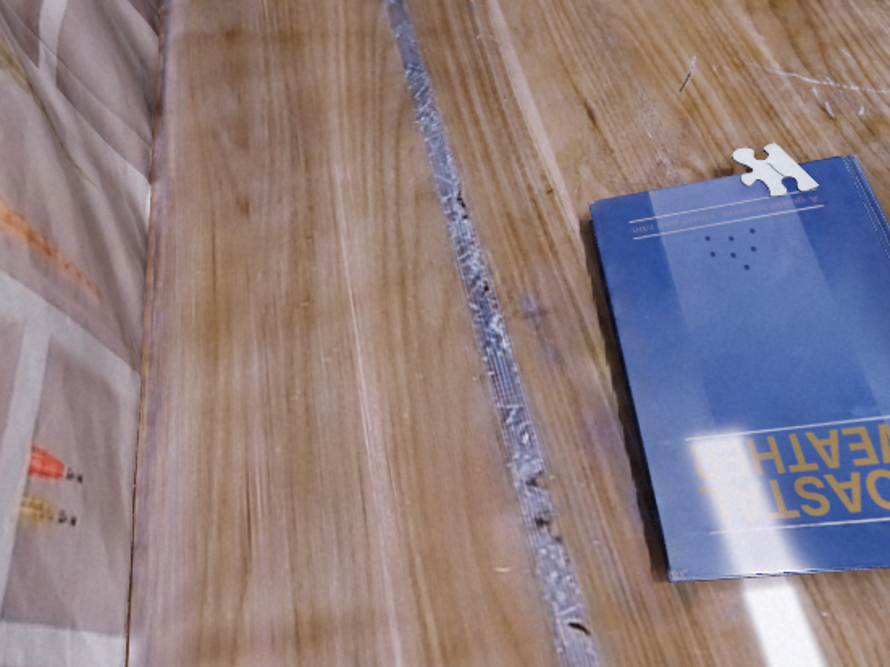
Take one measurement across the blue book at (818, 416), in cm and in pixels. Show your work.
Physical size: about 22.7 cm
Opposite edges: (768, 189), (853, 571)
Size in the image = sqrt((853 - 768)^2 + (571 - 189)^2) = 391 px
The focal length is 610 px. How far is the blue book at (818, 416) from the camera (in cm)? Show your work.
Depth = focal length * physical size / size in the image = 610 * 22.7 / 391 = 35.4 cm
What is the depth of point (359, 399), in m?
0.425
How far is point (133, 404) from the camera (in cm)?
44.7
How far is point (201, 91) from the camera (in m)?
0.619
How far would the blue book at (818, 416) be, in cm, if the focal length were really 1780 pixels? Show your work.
Depth = focal length * physical size / size in the image = 1780 * 22.7 / 391 = 103.3 cm
